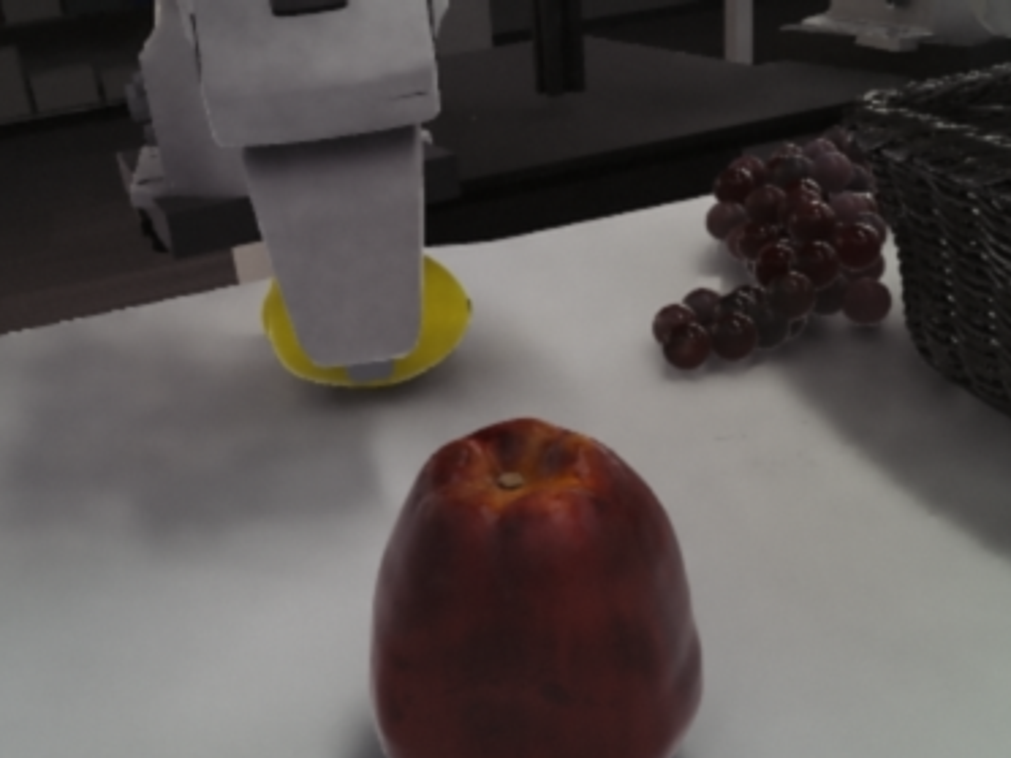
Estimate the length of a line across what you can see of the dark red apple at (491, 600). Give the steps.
Real size ~ 6.5 cm
Endpoints: (372, 600), (690, 600)
Size in the image = 690 - 372 = 318 px
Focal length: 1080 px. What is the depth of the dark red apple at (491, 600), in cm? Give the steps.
Distance from the camera = focal length * real size / size in the image = 1080 * 6.5 / 318 = 22.1 cm
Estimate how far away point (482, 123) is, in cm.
83.0
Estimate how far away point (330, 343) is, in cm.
33.0
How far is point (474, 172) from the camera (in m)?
0.694
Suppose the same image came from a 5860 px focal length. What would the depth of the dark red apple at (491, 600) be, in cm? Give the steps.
Distance from the camera = focal length * real size / size in the image = 5860 * 6.5 / 318 = 119.8 cm
